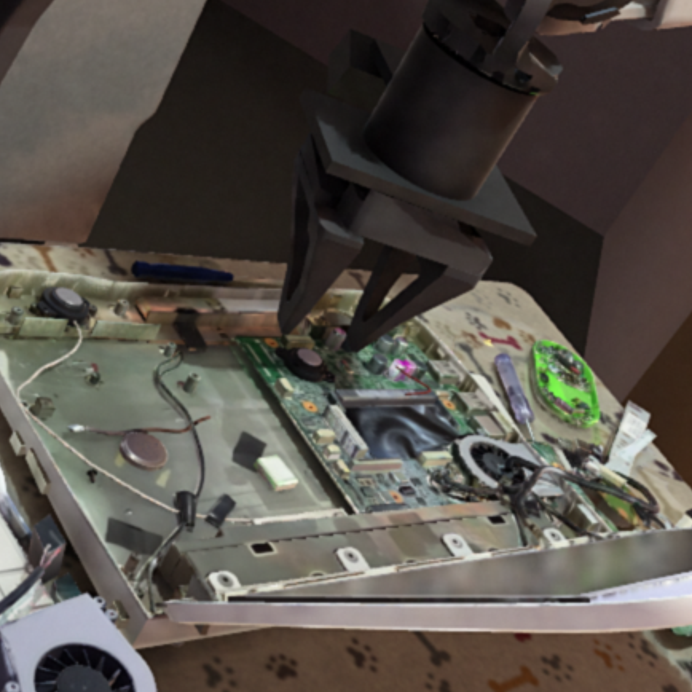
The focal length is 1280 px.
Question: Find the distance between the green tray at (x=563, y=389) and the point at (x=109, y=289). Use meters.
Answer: 0.293

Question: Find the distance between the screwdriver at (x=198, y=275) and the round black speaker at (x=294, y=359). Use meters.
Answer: 0.077

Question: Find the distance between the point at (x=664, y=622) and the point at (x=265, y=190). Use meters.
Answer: 2.248

